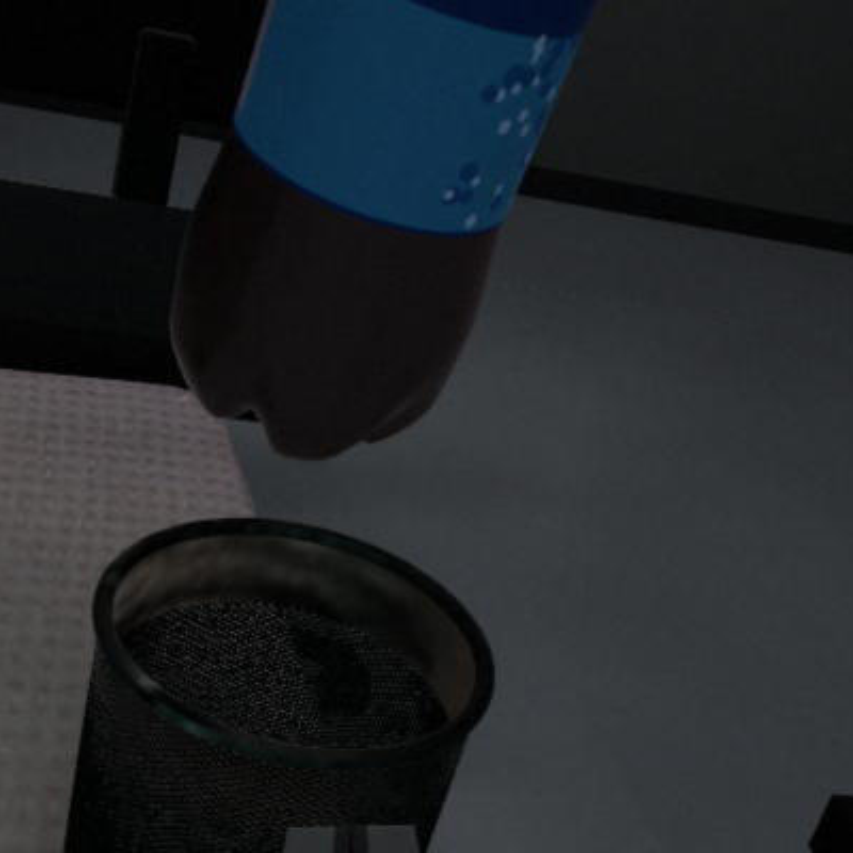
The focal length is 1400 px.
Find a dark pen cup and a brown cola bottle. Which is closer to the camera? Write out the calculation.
Dark pen cup: pixel (111, 811), depth ~ 29.3 cm
Brown cola bottle: pixel (399, 248), depth ~ 23.2 cm
Depths: 23.2 < 29.3
Closer: brown cola bottle
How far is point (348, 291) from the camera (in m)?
0.23
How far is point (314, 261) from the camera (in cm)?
23.3
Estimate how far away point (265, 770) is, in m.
0.27
